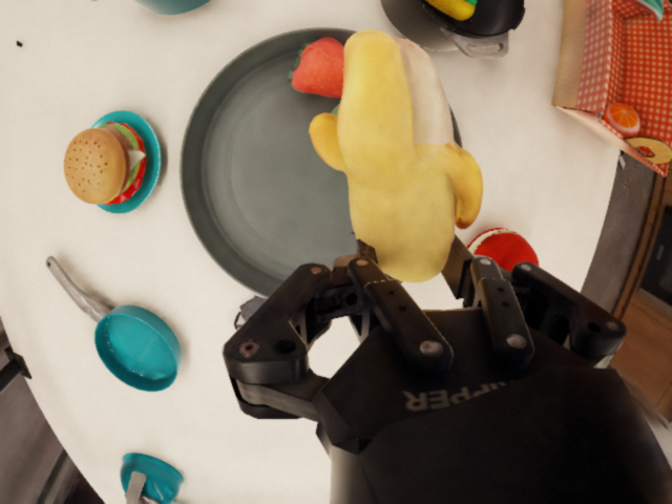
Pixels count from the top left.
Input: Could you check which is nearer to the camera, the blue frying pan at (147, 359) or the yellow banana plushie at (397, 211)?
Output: yellow banana plushie
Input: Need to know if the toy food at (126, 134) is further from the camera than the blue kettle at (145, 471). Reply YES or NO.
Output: NO.
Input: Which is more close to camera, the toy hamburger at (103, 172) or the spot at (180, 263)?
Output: toy hamburger at (103, 172)
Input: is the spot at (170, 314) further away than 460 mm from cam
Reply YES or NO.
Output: NO.
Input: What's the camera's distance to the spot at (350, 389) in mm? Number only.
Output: 72
